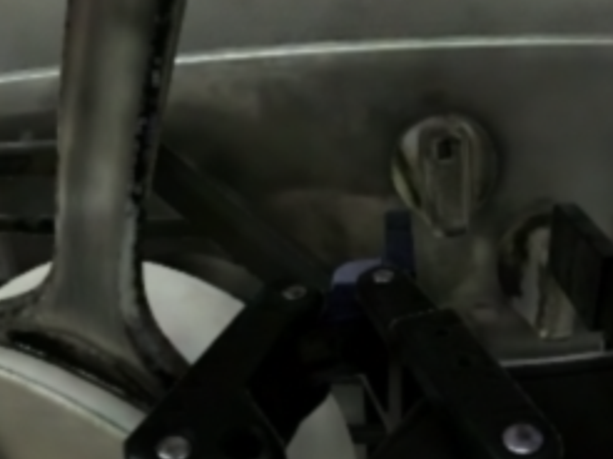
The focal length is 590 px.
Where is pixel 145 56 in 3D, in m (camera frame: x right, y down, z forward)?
(-0.031, -0.032, 0.105)

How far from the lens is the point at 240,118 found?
0.867ft

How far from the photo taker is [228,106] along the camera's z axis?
0.26 m

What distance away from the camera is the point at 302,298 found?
118 millimetres

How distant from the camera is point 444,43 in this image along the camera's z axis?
0.24 m

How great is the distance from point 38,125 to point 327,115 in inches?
6.16

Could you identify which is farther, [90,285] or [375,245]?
[375,245]

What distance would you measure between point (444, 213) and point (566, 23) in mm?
104

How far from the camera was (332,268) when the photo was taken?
281mm

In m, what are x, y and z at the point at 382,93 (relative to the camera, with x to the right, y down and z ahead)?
(0.033, -0.059, 0.248)

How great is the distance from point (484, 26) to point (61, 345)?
0.678ft

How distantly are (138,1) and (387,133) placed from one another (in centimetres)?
16.8

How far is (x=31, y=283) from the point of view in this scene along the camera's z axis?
206 millimetres

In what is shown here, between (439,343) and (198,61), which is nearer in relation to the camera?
(439,343)

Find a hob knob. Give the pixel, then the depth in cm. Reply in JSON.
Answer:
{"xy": [437, 170], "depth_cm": 20.9}

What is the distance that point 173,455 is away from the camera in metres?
0.08

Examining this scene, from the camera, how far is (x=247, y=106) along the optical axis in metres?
0.26

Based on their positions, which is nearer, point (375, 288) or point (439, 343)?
point (439, 343)
